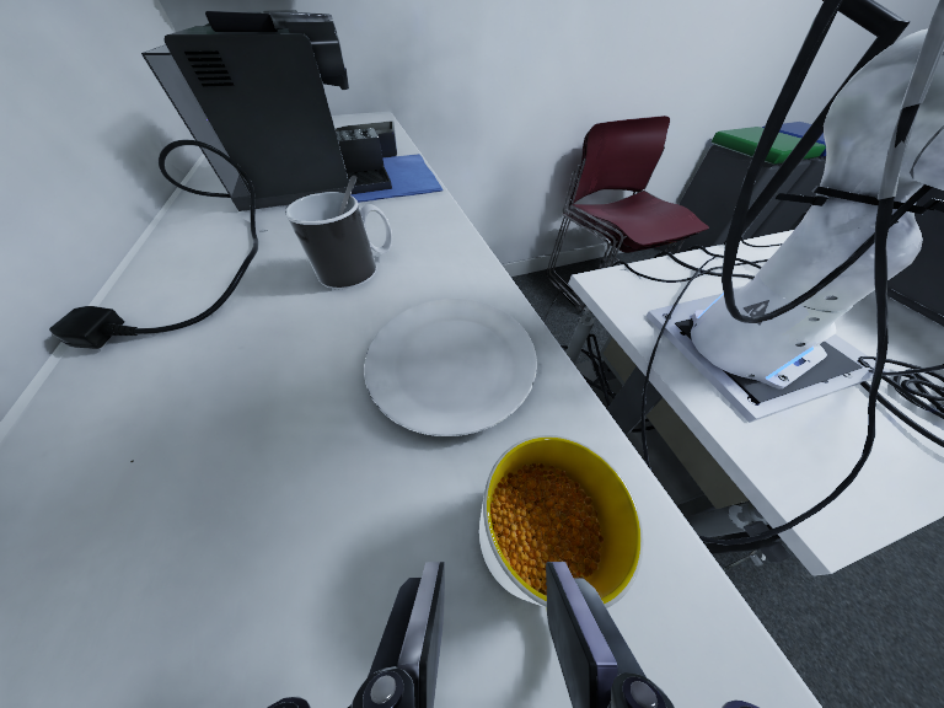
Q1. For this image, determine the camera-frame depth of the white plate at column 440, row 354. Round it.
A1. 33 cm

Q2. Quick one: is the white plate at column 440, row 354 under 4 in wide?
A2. no

